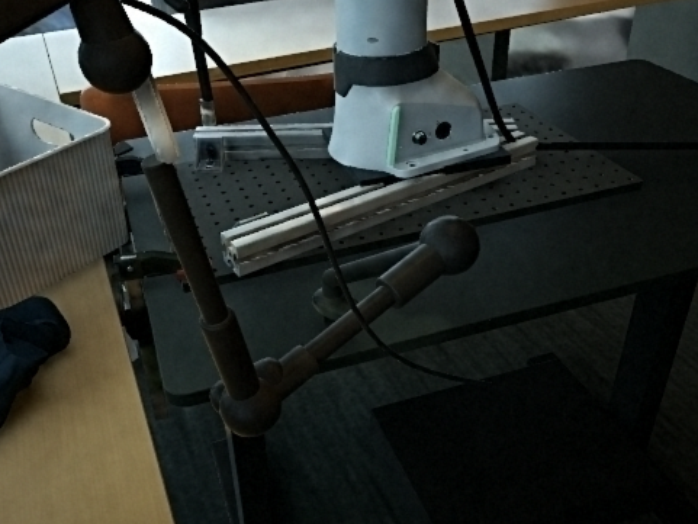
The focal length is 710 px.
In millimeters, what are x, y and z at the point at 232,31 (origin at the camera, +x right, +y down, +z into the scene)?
(-276, -549, 1670)

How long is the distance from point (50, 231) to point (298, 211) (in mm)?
282

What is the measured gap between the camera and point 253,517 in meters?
1.193

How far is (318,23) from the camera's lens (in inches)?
66.78

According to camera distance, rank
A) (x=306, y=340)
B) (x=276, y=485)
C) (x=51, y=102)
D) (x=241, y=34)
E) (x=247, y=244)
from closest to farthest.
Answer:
(x=306, y=340) → (x=247, y=244) → (x=51, y=102) → (x=276, y=485) → (x=241, y=34)

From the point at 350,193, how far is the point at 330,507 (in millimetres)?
834

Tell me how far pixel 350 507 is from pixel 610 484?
49.5 cm

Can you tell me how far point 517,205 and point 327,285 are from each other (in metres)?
0.327

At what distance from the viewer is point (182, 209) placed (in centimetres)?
33.4

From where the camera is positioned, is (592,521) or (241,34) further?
(241,34)

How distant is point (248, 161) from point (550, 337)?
1.138 m

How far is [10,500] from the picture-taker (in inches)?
22.56

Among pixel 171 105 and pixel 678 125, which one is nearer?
pixel 678 125

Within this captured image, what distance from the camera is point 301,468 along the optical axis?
154.0 centimetres

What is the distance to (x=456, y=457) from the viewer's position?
139.9 centimetres

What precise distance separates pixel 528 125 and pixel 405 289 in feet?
2.368

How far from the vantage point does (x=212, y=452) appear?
153.6 cm

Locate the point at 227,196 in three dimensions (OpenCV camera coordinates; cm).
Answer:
(-16.1, -8.6, 93.5)

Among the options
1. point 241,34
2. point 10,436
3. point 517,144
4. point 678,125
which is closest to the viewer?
point 10,436

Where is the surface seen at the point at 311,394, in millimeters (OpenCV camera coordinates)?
(-91, 316, 1722)

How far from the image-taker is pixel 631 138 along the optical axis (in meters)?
1.093

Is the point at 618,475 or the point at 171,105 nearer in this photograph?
the point at 171,105

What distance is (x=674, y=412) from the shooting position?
1.659 meters
